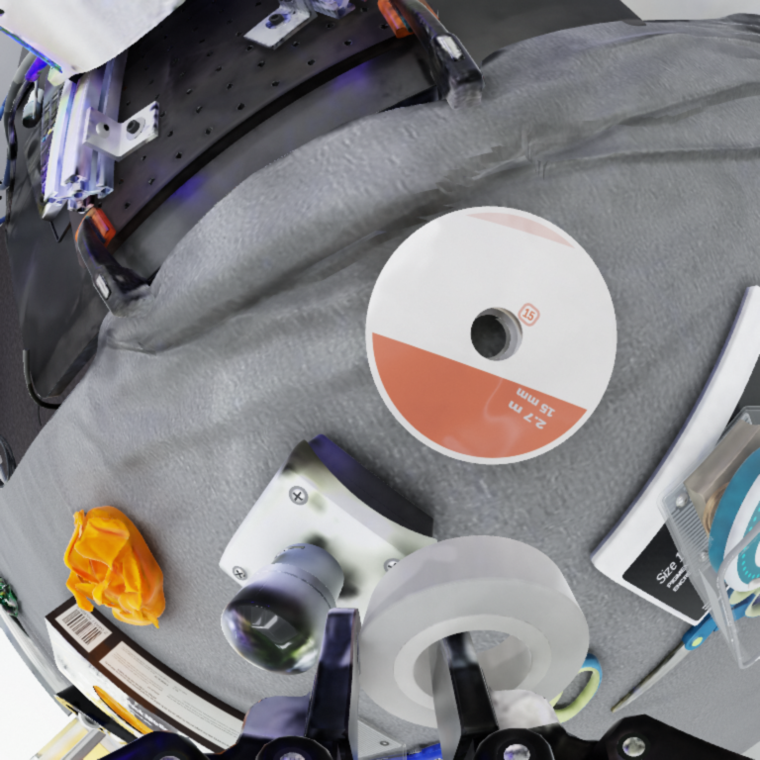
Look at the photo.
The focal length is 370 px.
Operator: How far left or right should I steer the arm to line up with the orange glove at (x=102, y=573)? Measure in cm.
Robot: left 21.2
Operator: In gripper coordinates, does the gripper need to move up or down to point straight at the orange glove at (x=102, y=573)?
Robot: down
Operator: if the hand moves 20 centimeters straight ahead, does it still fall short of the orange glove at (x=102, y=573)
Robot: no
